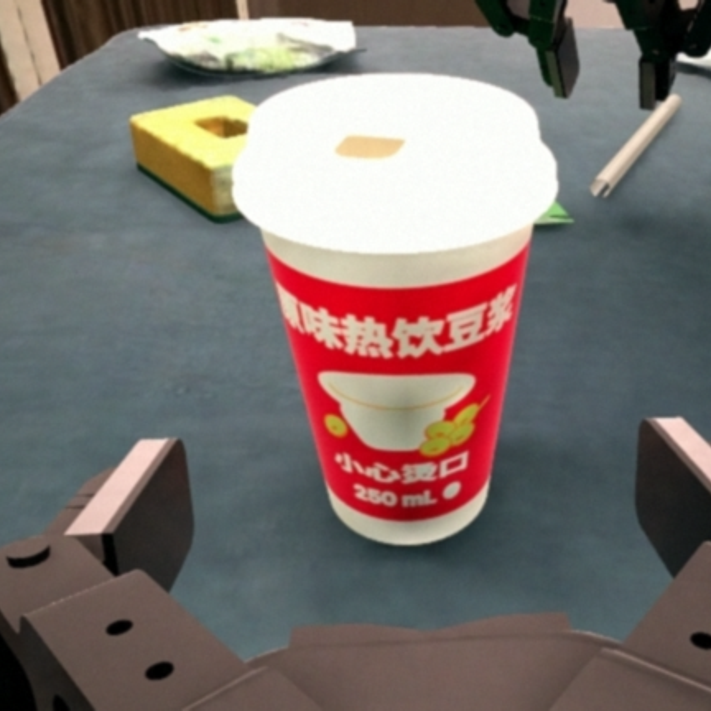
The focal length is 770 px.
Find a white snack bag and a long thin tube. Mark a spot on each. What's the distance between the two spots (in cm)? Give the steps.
White snack bag: at (252, 40), depth ~ 63.0 cm
Long thin tube: at (636, 148), depth ~ 48.4 cm
Offset in the image plane ~ 30.5 cm
Depth offset = 63.0 - 48.4 = 14.6 cm
Straight-line distance = sqrt(offset in the image plane**2 + depth offset**2) = sqrt(30.5**2 + 14.6**2) = 33.8 cm
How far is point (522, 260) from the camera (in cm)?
19.1
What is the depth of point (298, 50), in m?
0.642
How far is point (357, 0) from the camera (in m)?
1.372
